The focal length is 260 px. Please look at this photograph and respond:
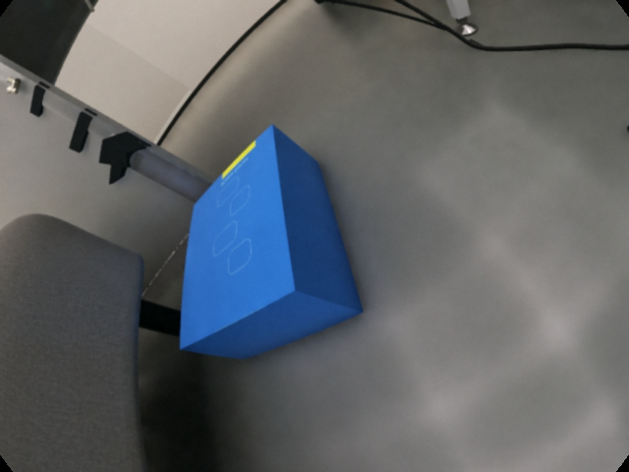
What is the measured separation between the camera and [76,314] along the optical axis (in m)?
0.164

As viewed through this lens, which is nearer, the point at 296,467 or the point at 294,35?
the point at 296,467

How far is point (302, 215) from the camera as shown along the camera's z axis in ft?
0.727

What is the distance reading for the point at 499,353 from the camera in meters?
0.134

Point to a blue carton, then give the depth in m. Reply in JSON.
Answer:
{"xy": [275, 209], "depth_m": 0.207}

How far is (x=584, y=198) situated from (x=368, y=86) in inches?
12.58

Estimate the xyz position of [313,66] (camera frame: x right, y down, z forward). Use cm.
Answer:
(-0.3, -38.2, 51.0)

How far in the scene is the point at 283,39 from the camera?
84.7cm

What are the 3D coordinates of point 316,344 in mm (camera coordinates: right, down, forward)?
(2, 103, 235)

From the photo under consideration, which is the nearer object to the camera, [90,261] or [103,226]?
[90,261]

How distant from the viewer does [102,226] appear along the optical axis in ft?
1.243

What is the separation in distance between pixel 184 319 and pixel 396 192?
254mm

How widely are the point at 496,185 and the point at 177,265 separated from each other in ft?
1.825

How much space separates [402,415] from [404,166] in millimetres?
224

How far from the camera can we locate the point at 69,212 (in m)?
0.330

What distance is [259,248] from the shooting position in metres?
0.201

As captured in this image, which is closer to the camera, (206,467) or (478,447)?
(478,447)

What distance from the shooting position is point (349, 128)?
1.085 ft
